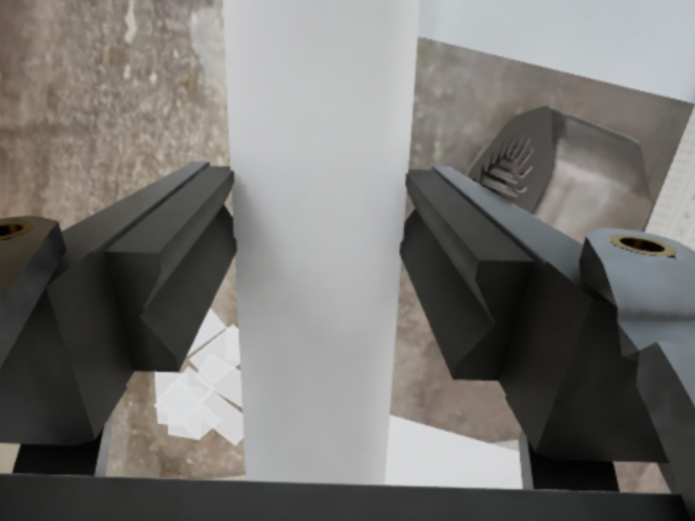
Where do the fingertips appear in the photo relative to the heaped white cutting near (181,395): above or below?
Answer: above
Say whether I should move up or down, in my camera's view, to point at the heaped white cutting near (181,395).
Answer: down
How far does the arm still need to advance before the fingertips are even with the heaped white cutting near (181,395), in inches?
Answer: about 3.8 inches
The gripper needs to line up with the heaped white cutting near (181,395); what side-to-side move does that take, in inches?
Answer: left: 3.7 inches
